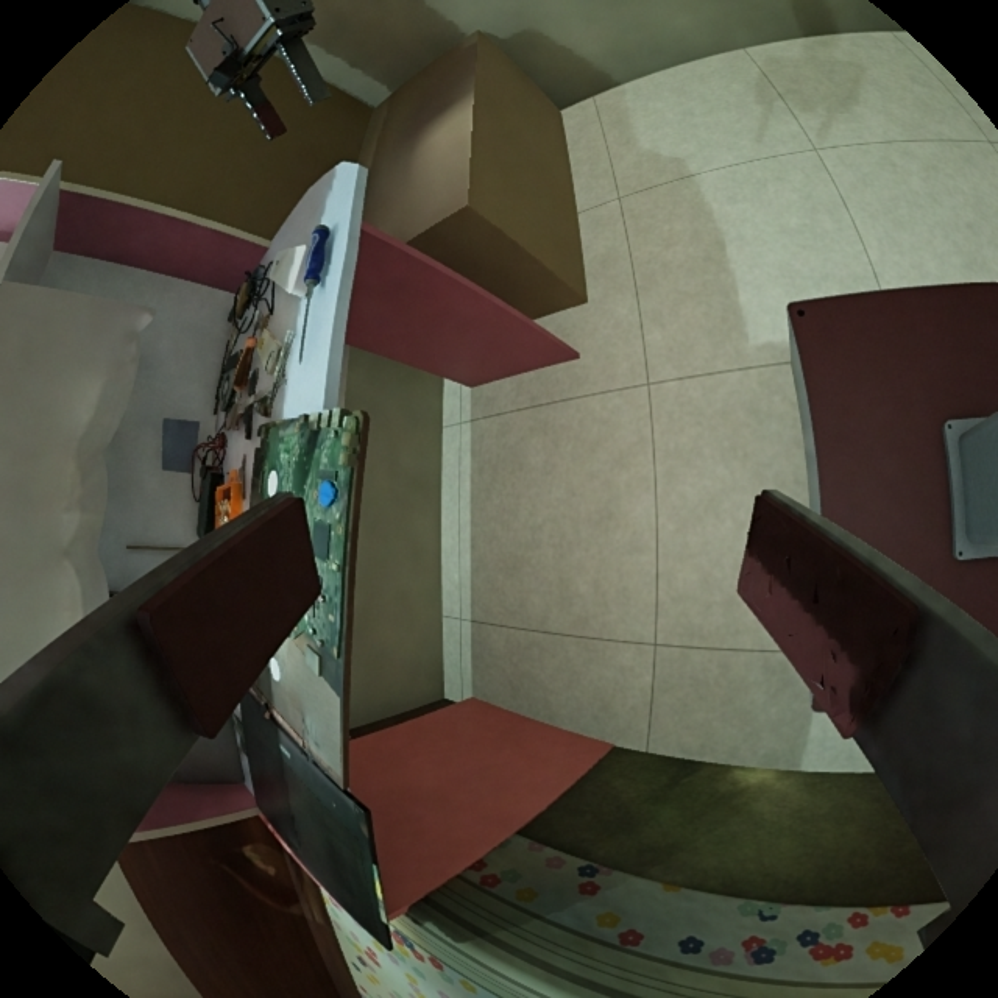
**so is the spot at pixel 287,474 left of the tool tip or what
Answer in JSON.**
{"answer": true}

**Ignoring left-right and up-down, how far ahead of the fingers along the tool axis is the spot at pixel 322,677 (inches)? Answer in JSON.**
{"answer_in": 7.8}

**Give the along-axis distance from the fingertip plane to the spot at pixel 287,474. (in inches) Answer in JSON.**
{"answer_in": 12.2}

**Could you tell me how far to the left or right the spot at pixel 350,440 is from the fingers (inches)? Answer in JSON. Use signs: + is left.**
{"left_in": 5.3}

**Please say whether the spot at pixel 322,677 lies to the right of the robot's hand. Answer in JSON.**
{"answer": false}

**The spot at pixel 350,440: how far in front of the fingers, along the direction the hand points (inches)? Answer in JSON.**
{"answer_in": 9.5}

